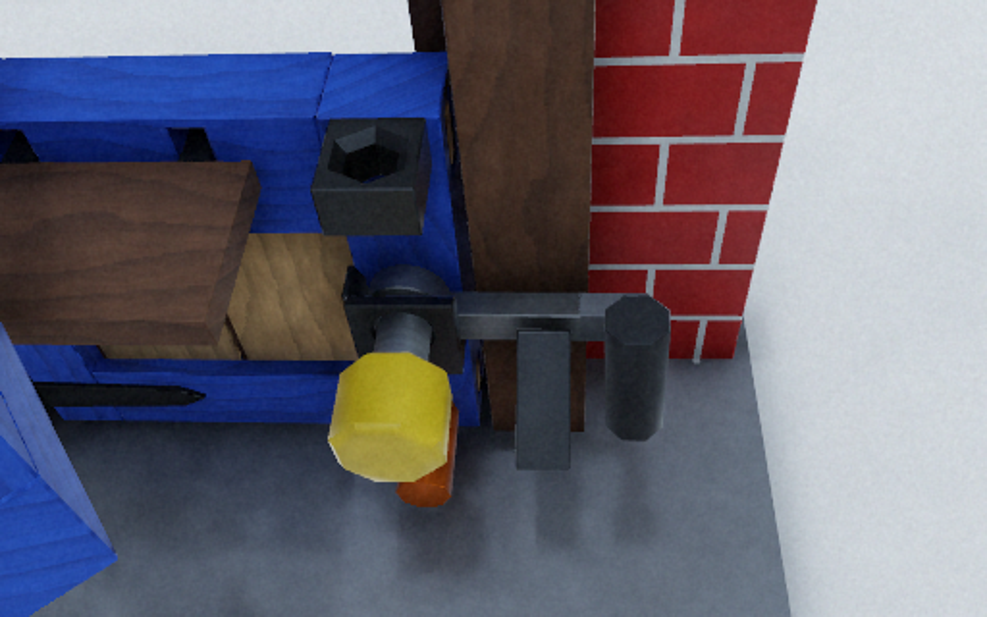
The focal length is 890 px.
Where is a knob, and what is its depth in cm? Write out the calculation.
Location: (378, 436)
Edge pixels: (384, 481), (399, 312)
Apparent size = sqrt((399 - 384)**2 + (481 - 312)**2) = 170 px
Real size ~ 2.7 cm
Distance from the camera = focal length * real size / apparent size = 890 * 2.7 / 170 = 14.1 cm
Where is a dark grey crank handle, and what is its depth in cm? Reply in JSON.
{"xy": [644, 386], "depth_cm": 12.7}
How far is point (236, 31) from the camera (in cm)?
31.5
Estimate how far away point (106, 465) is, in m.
0.191
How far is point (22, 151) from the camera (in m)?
0.137
